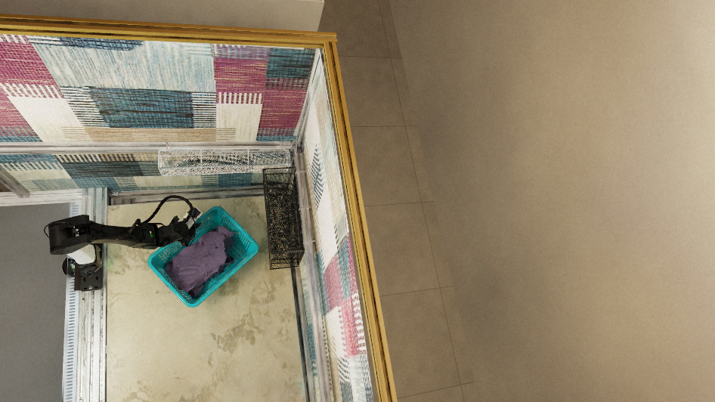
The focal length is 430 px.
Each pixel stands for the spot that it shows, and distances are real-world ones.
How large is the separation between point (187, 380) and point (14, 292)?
695 mm

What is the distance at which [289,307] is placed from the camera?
5.960ft

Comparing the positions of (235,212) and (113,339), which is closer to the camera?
(113,339)

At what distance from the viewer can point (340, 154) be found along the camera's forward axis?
1.045m

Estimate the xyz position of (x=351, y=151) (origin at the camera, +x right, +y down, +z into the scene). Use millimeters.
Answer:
(-17, -117, 1032)

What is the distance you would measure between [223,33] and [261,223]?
0.998 meters

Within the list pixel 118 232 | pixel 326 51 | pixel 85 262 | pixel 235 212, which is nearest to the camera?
pixel 326 51

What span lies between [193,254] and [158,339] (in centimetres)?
34.2

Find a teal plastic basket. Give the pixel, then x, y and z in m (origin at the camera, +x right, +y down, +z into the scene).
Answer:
(253, 247), at (-0.428, 0.190, 1.781)

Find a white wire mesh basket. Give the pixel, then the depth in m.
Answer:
[161,167], 1.528 m

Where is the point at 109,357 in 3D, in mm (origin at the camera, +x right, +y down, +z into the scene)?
(-907, 570, 1595)

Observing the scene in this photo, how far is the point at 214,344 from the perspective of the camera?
169.6 centimetres

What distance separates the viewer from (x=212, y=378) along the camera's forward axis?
65.15 inches

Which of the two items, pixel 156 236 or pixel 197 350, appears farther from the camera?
pixel 197 350

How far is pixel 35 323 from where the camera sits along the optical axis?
1.574 m

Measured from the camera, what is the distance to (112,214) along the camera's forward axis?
176.7cm

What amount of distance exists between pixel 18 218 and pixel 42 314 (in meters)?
0.386

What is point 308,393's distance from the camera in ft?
5.749

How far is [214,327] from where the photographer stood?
171.7 cm

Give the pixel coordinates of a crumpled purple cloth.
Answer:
(185, 276)

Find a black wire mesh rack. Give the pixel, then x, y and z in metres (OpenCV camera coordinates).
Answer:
(300, 254), at (-0.226, 0.207, 1.693)
